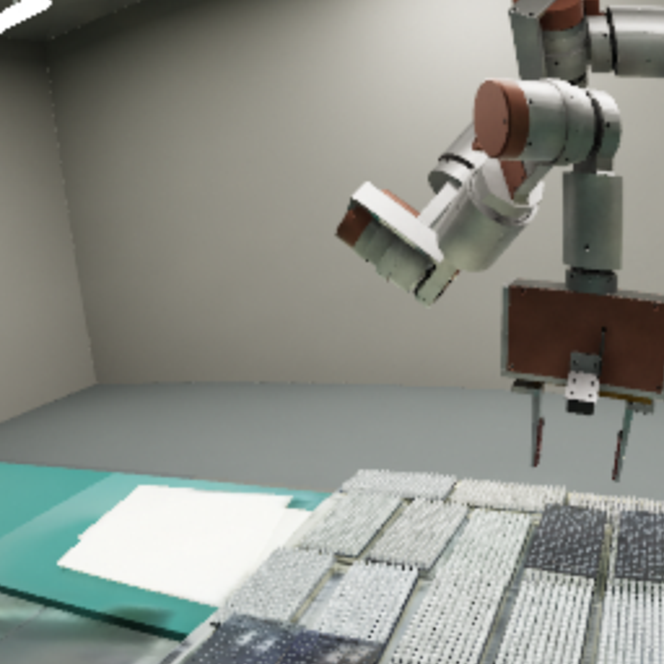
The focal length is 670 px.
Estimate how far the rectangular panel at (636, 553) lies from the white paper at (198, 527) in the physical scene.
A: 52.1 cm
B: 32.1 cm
A: 52.1 cm
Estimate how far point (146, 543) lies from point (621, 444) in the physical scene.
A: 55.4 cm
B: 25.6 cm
A: 55.4 cm
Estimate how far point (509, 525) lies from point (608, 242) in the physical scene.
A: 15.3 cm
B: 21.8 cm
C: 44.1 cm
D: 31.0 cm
D: 31.0 cm
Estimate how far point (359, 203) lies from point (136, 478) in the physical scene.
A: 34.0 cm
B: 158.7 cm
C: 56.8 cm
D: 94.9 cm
C: 56.8 cm
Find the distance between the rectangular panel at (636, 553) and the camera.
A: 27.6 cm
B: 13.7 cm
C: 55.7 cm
C: 55.7 cm
